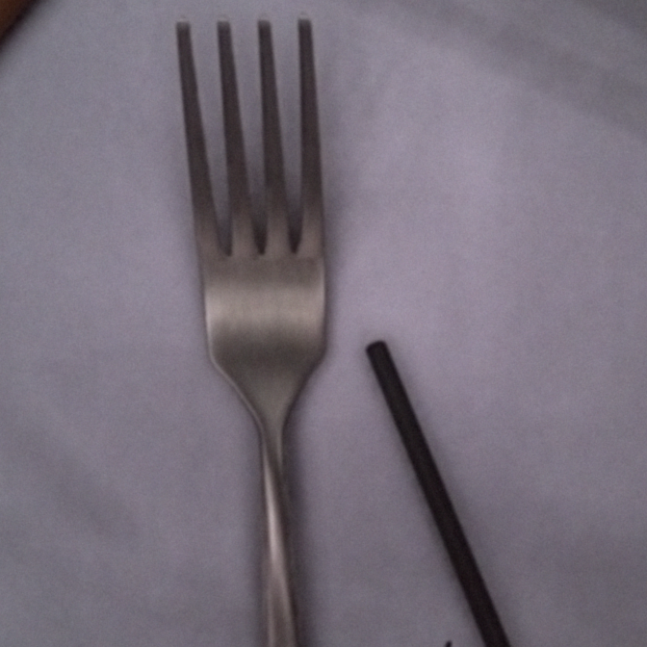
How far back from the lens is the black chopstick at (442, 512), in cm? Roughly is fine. 12 centimetres
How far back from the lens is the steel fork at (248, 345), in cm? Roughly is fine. 12 centimetres
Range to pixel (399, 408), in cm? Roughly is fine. 12 centimetres
